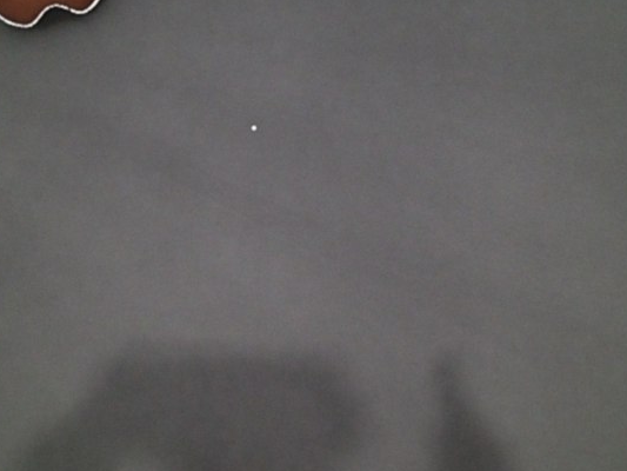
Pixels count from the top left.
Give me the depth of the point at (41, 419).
30.4 cm.

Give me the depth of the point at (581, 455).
30.8 cm.

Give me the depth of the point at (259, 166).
35.6 cm.

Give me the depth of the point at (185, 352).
31.8 cm.

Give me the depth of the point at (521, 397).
31.6 cm.

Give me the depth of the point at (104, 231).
33.9 cm.

